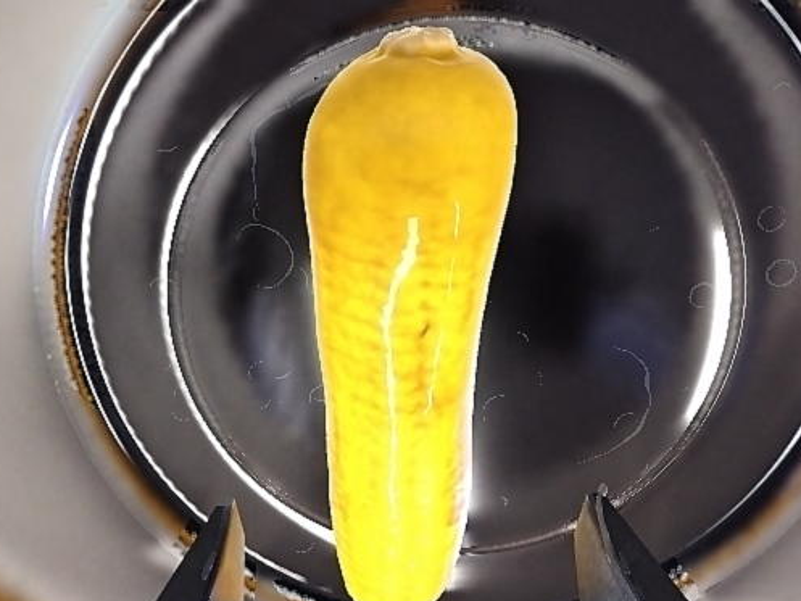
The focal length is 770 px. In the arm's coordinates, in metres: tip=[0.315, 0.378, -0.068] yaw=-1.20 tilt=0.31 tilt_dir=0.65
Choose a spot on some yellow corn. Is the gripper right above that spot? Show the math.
Yellow corn: at (419, 292)
Going straight down, the gripper lands at: (412, 440)
Offset right in the image: about 0.000 m
Offset up in the image: about 0.031 m
Image right, in the arm's axes = (cos(yaw), sin(yaw)) = (cos(-1.20), sin(-1.20)) = (0.362, -0.932)
Image up, in the arm's axes = (-sin(yaw), cos(yaw)) = (0.932, 0.362)
Move = offset right * image right + offset up * image up = 0.000 * (0.362, -0.932) + 0.031 * (0.932, 0.362) = (0.029, 0.011) m
New position = tip + move = (0.315, 0.378) + (0.029, 0.011) = (0.344, 0.389) m
Length of the move = sqrt(0.029^2 + 0.011^2) = 0.031 m
Lined up (within 0.02 m)? 0.031 >= 0.02, so no
